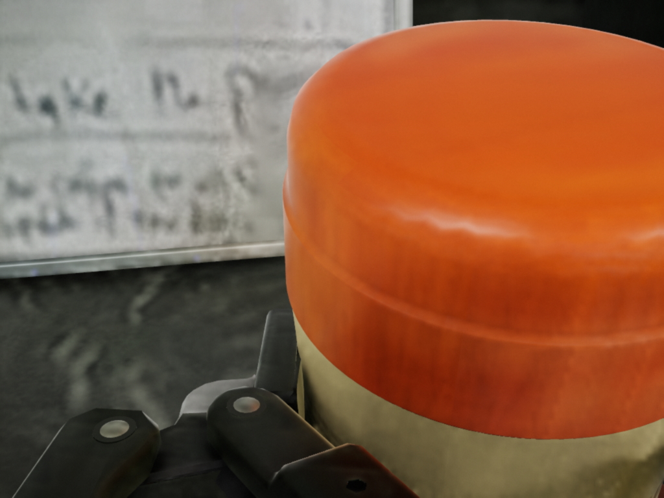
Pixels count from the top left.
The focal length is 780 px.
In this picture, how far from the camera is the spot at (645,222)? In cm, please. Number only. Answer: 9.1
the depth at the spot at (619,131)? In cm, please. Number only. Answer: 10.6
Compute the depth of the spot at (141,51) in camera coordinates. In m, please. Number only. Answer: 0.357
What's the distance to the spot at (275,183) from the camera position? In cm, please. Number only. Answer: 38.2
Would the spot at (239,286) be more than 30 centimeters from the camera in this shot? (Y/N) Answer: Y
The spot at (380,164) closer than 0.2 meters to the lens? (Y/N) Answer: Y
